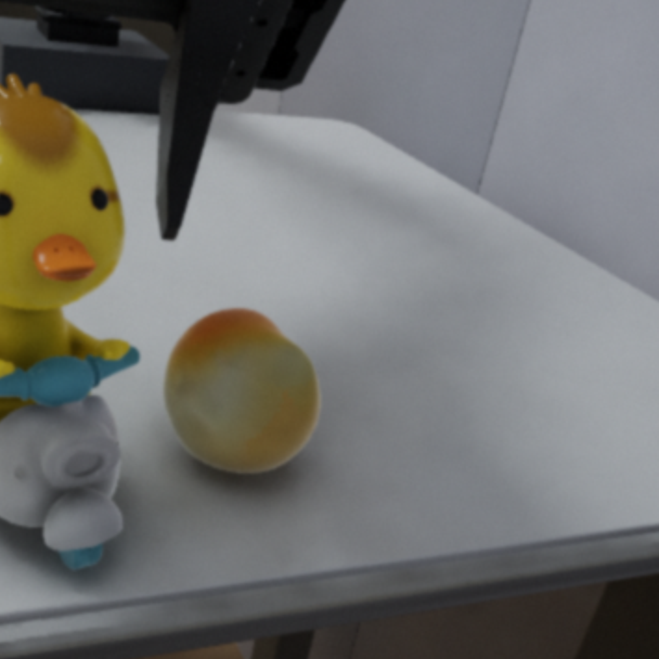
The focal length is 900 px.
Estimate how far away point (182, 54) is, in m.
0.250
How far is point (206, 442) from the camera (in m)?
0.292
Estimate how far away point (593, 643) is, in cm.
48.2
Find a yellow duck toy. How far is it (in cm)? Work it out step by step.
Position in the image: (51, 366)
Edges: (2, 517), (44, 96)
Size in pixels = √((44 − 2)² + (517 − 96)²) = 423 px
Physical size ≈ 11.1 cm
Distance = focal length × physical size ÷ size in pixels = 900 × 11.1 ÷ 423 = 23.6 cm
